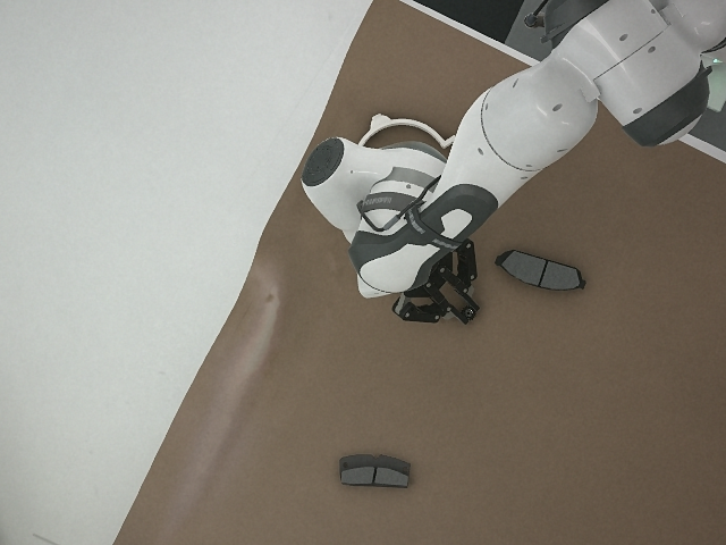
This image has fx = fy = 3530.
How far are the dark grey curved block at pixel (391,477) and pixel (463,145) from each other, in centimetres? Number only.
59
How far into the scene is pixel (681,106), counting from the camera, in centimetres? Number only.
391
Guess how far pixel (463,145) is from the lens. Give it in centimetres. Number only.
402
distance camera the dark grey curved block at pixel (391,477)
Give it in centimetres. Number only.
445
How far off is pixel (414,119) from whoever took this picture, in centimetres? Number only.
450
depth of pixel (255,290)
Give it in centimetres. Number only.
448
